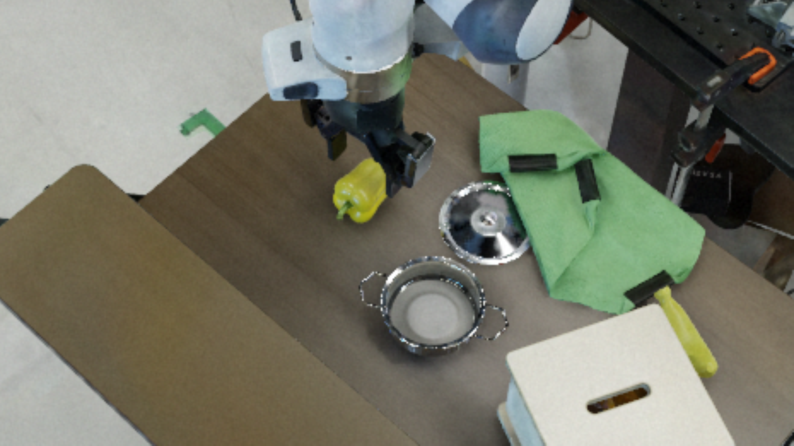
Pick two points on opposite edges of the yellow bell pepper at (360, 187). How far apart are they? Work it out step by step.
Actual size: about 6.0 cm
Edge pixels: (360, 162), (360, 222)
Apparent size = 222 - 162 = 60 px
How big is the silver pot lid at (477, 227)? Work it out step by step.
Actual size: about 8.1 cm
Edge pixels: (445, 241), (517, 210)
Apparent size = sqrt((517 - 445)^2 + (241 - 210)^2) = 78 px
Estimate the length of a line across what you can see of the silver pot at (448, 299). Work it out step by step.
Actual size: about 10.1 cm
Edge pixels: (394, 337), (473, 273)
Apparent size = sqrt((473 - 394)^2 + (337 - 273)^2) = 102 px
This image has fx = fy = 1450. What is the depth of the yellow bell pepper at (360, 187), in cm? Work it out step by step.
Distance = focal length * actual size / apparent size = 1450 * 6.0 / 60 = 145.0 cm
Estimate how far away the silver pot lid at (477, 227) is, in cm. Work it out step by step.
Distance = focal length * actual size / apparent size = 1450 * 8.1 / 78 = 150.6 cm
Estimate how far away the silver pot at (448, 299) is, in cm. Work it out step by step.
Distance = focal length * actual size / apparent size = 1450 * 10.1 / 102 = 143.6 cm
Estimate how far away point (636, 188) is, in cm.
146.8
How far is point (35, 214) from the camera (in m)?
1.321
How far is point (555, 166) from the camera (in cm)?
146.4
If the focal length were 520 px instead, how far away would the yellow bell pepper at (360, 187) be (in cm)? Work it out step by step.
Distance = focal length * actual size / apparent size = 520 * 6.0 / 60 = 52.0 cm
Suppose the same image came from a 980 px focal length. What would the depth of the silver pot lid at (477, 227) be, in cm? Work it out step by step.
Distance = focal length * actual size / apparent size = 980 * 8.1 / 78 = 101.8 cm
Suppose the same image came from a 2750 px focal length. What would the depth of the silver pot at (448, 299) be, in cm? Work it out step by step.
Distance = focal length * actual size / apparent size = 2750 * 10.1 / 102 = 272.3 cm
